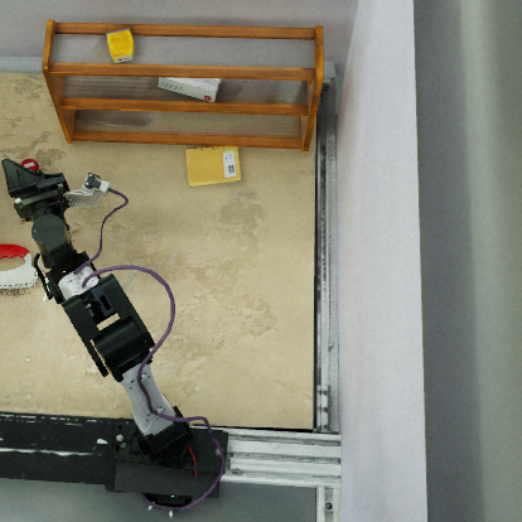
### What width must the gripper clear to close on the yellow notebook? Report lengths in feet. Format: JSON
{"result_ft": 0.3}

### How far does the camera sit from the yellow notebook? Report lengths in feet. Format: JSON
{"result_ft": 6.7}

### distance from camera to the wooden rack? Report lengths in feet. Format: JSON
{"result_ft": 6.4}

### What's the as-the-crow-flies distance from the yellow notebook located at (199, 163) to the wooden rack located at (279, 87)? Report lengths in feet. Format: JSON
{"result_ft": 0.8}

